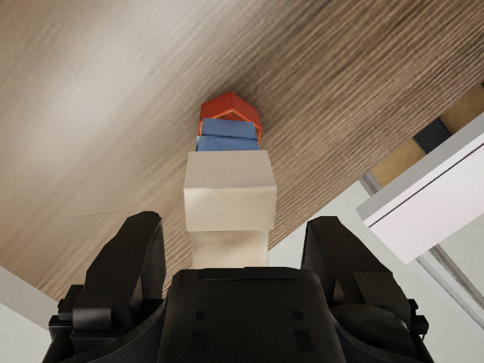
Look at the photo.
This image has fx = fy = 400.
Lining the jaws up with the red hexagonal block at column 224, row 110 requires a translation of 0.1in left and 0.8in up.
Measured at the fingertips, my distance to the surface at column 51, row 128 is 7.2in.
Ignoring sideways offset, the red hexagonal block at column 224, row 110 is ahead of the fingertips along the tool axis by 3.9in.
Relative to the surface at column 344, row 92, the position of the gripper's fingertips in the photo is lower.
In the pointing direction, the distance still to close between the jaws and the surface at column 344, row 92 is 5.5in.
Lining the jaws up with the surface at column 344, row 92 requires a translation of 3.0in right and 0.9in up.
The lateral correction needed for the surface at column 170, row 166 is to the left.
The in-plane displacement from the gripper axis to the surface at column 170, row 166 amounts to 1.7in left and 1.2in down.
